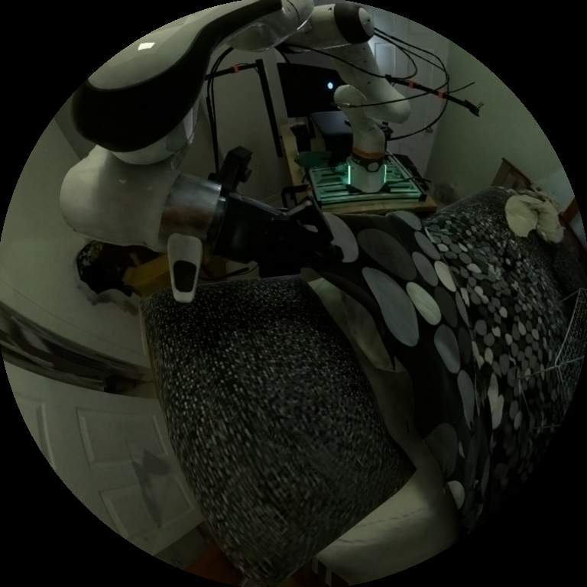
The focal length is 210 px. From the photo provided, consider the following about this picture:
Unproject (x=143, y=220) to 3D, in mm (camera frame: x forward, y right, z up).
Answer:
(138, -131, 64)

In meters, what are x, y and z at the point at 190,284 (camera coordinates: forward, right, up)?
(0.180, -0.098, 0.008)

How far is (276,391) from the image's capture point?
0.290 m

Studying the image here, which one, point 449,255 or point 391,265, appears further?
point 449,255

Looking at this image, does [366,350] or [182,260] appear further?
[366,350]

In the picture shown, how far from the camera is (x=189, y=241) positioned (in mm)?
163

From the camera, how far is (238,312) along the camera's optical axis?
1.223 ft

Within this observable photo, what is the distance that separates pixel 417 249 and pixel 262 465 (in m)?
0.530

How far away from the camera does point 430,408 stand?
22.9 cm

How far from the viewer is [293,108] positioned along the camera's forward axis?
0.844 metres

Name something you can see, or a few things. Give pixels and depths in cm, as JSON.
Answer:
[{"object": "black speckled pillow", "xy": [287, 431], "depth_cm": 25.3}, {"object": "cream crumpled cloth", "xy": [510, 208], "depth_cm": 56.2}]

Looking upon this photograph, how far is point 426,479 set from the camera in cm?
28.8

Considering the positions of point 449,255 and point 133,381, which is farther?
point 133,381

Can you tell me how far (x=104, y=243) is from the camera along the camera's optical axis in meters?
0.762

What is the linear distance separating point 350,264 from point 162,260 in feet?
3.405

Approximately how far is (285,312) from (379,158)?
60.0 centimetres

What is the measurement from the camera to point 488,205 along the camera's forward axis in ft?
2.054

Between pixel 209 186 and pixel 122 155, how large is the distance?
0.296 ft
